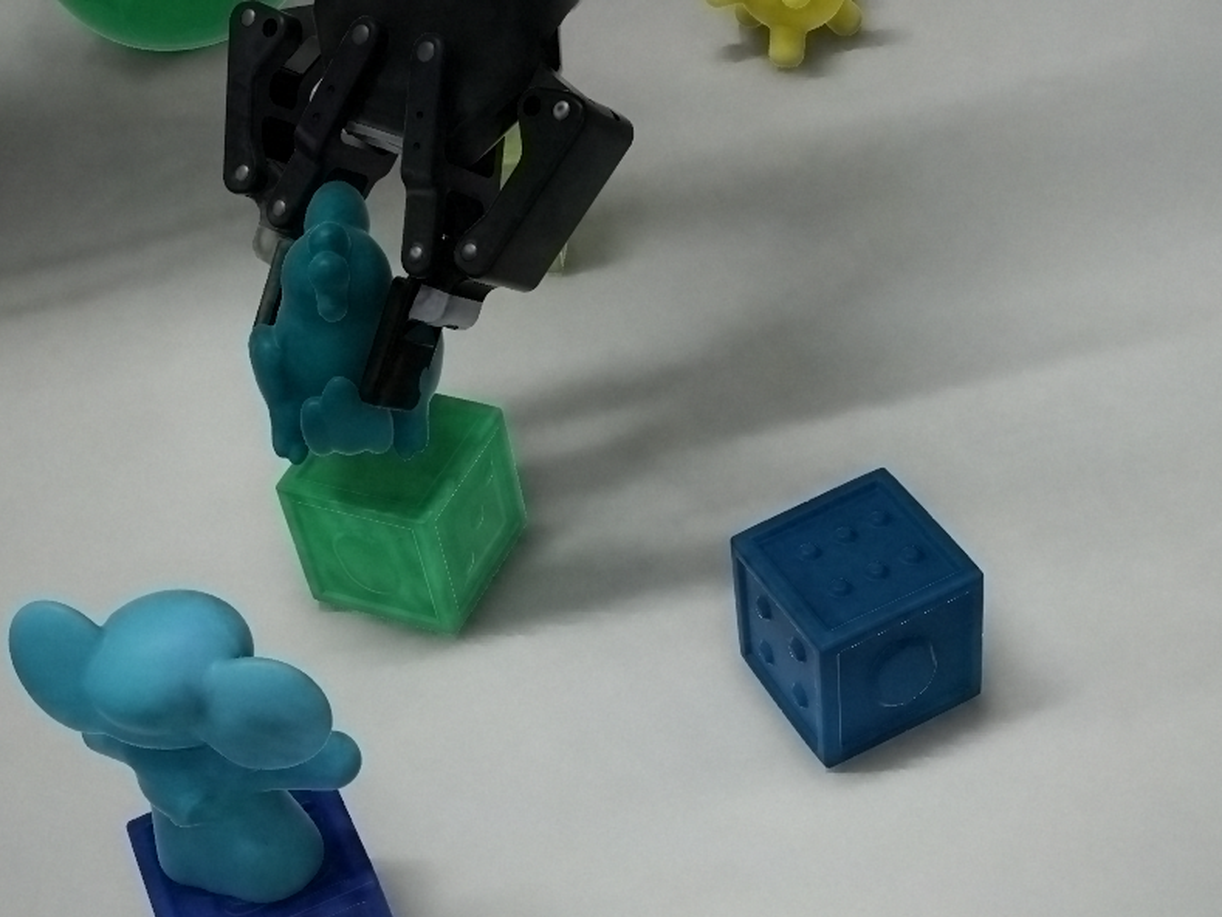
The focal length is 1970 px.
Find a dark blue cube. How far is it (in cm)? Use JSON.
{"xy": [834, 635], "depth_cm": 55.1}
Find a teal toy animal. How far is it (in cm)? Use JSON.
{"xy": [291, 378], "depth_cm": 57.6}
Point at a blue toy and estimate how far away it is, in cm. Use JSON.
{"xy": [151, 666], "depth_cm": 45.5}
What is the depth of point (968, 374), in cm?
70.6
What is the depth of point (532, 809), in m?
0.585
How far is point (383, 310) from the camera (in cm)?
56.6
